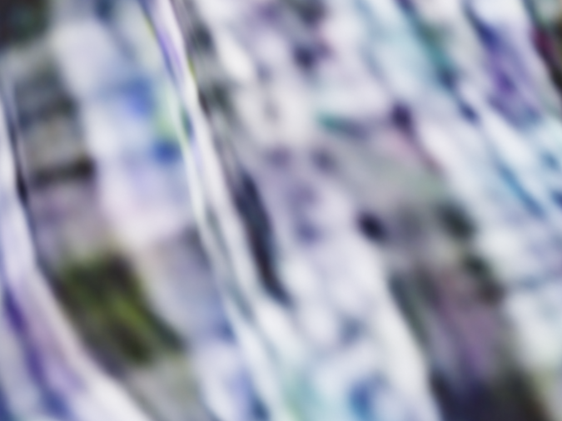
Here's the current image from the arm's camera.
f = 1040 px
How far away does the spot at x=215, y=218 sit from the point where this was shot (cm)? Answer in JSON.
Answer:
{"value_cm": 18.2}
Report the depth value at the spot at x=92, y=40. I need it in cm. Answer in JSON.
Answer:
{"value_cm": 19.2}
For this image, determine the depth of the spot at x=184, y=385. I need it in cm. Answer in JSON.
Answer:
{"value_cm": 17.0}
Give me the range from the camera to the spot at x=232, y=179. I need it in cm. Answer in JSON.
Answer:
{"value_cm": 18.6}
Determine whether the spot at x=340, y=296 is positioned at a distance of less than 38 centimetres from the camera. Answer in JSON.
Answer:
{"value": true}
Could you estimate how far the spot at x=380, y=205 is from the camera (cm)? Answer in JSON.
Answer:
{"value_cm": 18.3}
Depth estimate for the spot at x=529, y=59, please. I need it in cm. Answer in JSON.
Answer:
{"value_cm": 19.0}
